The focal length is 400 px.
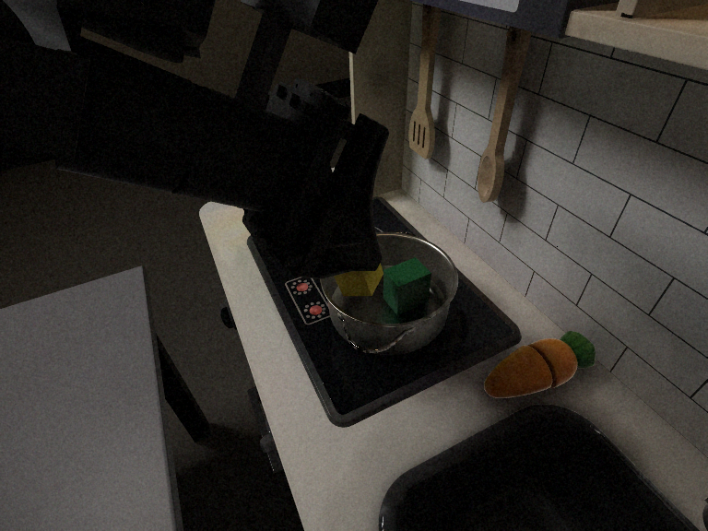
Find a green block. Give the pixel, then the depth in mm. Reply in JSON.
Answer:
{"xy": [407, 289], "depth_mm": 369}

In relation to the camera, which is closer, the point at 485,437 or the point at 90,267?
the point at 485,437

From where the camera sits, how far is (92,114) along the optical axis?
0.522 feet

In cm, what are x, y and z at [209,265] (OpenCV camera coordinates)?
(-47.2, 0.2, 131.5)

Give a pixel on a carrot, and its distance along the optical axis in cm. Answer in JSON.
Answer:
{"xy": [509, 383], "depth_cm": 30.6}

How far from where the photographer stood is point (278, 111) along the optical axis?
9.63 inches

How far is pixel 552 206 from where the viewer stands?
1.107 ft

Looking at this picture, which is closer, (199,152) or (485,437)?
(199,152)

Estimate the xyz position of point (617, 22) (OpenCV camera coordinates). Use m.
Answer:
(0.099, -0.091, 0.151)

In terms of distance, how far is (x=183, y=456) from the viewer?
0.854 metres

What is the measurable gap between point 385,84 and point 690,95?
307mm

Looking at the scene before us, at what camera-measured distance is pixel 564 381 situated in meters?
0.311

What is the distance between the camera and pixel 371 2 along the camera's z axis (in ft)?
0.566

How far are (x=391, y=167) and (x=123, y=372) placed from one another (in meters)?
0.428

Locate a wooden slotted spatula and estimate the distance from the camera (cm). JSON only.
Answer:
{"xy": [420, 146], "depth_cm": 45.1}

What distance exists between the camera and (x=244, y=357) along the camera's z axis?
3.406 ft

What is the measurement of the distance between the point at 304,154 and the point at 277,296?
0.738 feet

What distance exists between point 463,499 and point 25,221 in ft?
6.170

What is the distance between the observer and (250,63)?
0.208m

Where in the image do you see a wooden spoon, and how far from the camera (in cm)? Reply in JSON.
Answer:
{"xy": [489, 166], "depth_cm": 36.4}

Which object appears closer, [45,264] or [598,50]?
[598,50]
